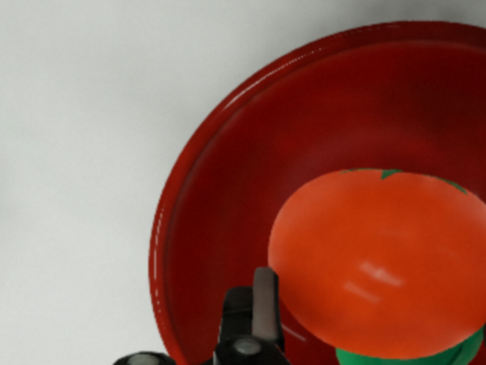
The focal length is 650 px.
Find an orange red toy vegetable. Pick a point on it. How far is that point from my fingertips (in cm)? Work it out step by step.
Where the fingertips would meet: pixel (380, 298), depth: about 16.8 cm
Orange red toy vegetable: pixel (397, 267), depth: about 13.4 cm
Forward = object depth - fingertip depth = 13.4 - 16.8 = -3.4 cm
Right of the fingertips: about -0.3 cm
Down from the fingertips: about -1.0 cm
Straight-line distance = sqrt(forward^2 + right^2 + down^2) = sqrt((-3.4)^2 + (-0.3)^2 + (-1.0)^2) = 3.6 cm
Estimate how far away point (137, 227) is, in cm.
25.8
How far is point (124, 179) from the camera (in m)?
0.251
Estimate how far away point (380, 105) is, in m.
0.230
